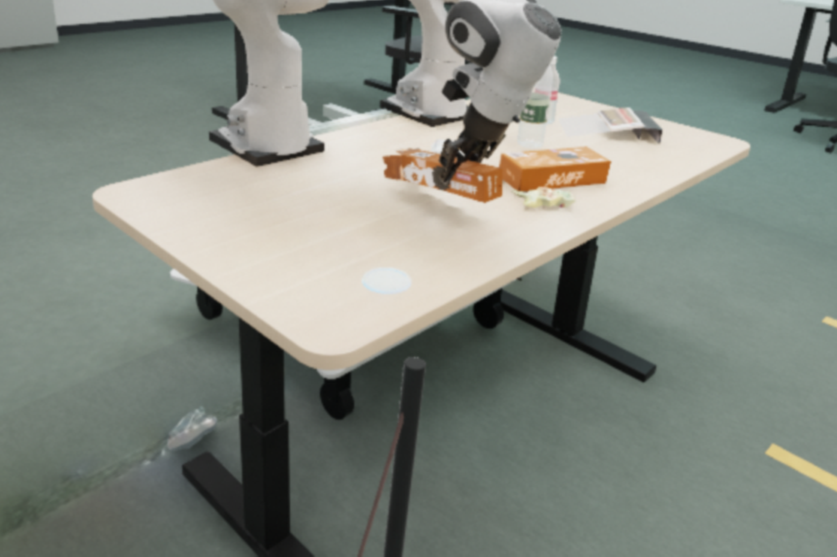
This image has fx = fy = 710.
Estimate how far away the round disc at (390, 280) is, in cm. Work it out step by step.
Actual size ≈ 7.3 cm
Edge pixels: (362, 280), (410, 280)
Size in the image = 410 − 362 = 48 px
Depth = focal length × actual size / size in the image = 710 × 7.3 / 48 = 108.0 cm
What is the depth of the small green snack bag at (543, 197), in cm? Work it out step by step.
Actual size ≈ 10.7 cm
Edge pixels: (518, 197), (575, 197)
Size in the image = 575 − 518 = 57 px
Depth = focal length × actual size / size in the image = 710 × 10.7 / 57 = 133.3 cm
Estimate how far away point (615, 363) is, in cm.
205.6
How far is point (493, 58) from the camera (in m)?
1.095
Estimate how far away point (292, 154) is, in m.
1.508
